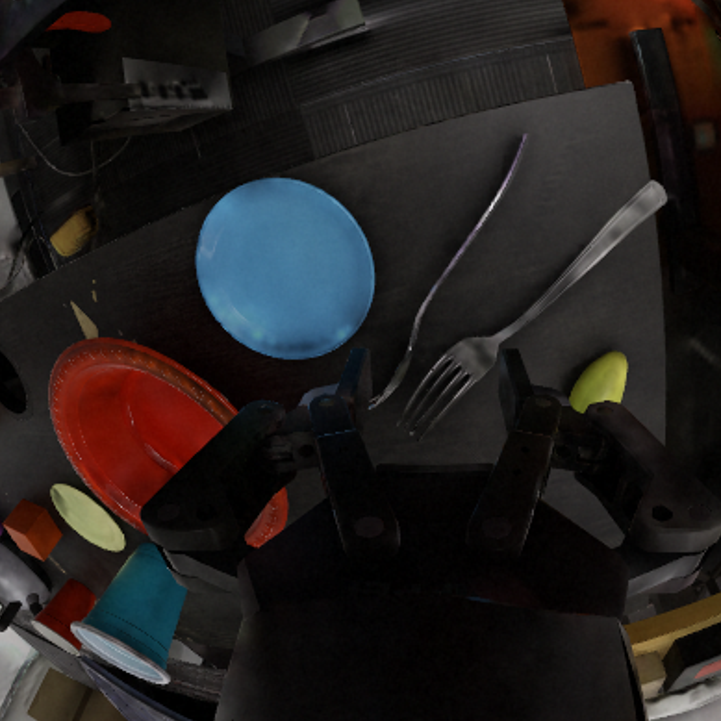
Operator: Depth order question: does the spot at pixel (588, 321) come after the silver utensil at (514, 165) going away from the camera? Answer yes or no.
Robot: Yes.
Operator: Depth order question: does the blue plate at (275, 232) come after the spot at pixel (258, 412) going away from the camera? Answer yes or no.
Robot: Yes.
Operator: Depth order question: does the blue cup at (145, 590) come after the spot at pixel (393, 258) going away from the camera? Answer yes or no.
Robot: Yes.
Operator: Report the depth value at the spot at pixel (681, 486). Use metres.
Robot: About 0.087 m.
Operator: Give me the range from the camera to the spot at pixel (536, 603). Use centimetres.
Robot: About 7.2 cm.
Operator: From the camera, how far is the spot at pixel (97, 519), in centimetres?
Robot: About 40.4 cm.
